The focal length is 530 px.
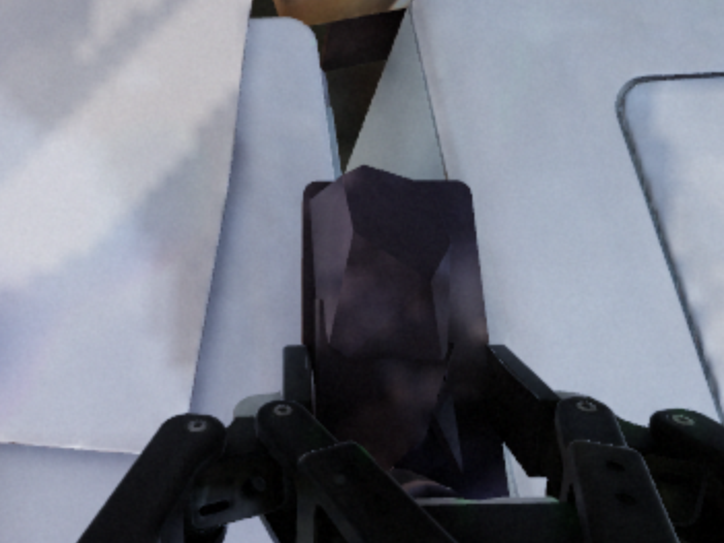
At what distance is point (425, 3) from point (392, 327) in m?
0.22

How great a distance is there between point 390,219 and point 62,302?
14.3cm

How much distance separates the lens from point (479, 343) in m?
0.17

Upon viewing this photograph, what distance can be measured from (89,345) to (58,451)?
4.1 centimetres

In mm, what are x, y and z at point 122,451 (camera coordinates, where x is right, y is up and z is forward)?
(-90, -67, 193)

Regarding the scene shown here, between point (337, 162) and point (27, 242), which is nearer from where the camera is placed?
point (27, 242)

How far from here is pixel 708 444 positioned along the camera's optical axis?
12.0 centimetres

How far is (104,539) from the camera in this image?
79 mm

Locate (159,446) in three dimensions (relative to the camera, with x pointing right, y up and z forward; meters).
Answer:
(-0.040, -0.034, 0.102)

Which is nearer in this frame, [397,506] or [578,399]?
[397,506]

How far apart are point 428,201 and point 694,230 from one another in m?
0.19

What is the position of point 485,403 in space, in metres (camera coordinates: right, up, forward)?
(0.036, -0.039, 0.167)

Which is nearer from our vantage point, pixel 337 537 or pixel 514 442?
pixel 337 537

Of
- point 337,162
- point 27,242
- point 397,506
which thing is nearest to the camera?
point 397,506

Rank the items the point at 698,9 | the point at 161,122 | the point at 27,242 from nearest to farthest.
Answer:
the point at 27,242, the point at 161,122, the point at 698,9

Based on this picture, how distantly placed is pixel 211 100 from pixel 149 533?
0.20 metres

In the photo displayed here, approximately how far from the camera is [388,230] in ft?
0.46

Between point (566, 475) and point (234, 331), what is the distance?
0.14 m

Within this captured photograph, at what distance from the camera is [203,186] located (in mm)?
228

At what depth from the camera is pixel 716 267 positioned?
0.890ft

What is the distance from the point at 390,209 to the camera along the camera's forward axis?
0.14 m

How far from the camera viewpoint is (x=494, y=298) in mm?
252

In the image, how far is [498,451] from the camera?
0.536ft
